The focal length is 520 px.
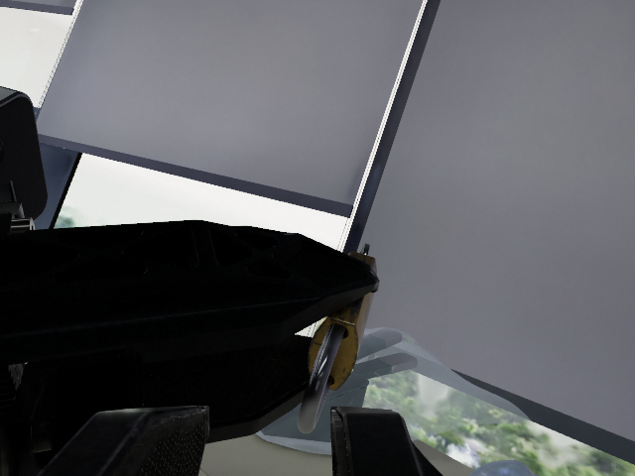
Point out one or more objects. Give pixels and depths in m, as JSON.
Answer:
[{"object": "brass padlock", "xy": [330, 334], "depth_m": 0.108}]

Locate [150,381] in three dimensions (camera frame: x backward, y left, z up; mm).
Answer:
(-119, 39, -33)

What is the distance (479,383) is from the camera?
0.957 m

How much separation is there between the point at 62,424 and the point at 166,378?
0.93 inches

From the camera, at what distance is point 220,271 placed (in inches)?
3.67

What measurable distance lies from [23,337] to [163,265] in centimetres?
2.5

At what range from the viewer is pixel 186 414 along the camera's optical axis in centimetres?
8.0

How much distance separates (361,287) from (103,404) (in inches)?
2.57

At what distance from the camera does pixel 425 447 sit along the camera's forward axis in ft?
2.217

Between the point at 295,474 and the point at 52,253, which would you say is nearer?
the point at 52,253

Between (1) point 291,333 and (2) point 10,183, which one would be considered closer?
(1) point 291,333

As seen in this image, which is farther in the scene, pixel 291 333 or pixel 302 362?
pixel 302 362

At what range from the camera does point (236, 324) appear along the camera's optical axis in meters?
0.094

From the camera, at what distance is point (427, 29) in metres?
1.304

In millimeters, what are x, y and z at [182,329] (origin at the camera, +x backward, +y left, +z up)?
(-91, 24, -16)

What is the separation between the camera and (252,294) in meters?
0.098

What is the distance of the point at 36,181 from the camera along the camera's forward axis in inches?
6.15
